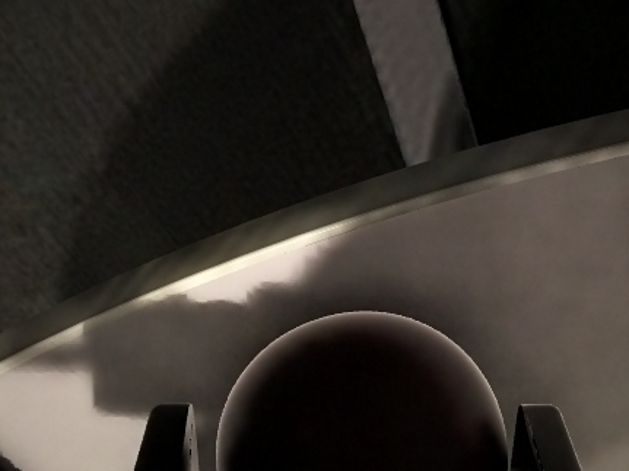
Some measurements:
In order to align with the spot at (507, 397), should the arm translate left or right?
right

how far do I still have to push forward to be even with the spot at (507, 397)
0.8 inches

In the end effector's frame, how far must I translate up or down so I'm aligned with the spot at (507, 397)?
down: 0.4 inches

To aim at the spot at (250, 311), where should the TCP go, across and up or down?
left: 0.8 inches, then up: 0.5 inches

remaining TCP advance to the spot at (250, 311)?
0.8 inches

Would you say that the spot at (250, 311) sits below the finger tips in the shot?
no

